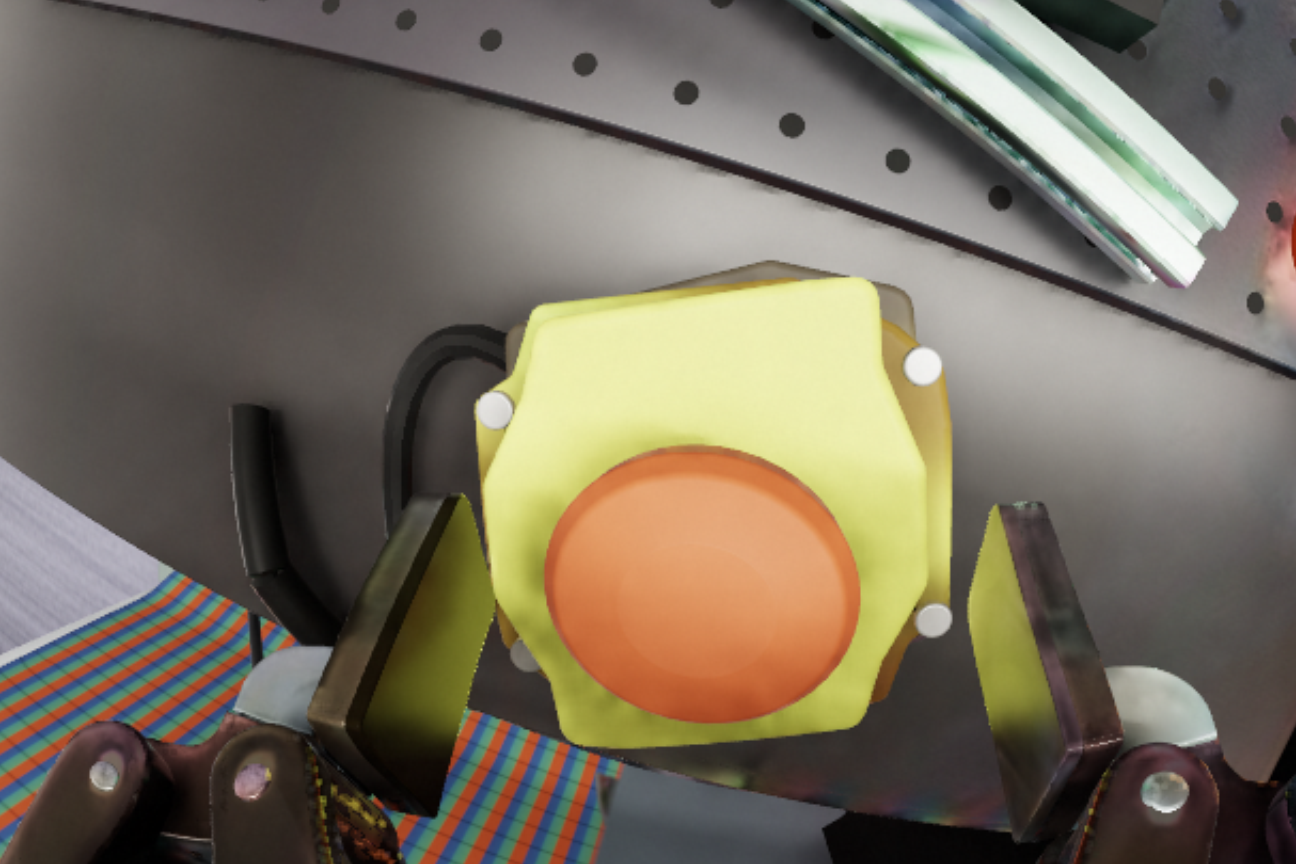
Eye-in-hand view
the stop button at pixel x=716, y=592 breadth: 8.3 cm
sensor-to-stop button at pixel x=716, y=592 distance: 9.2 cm
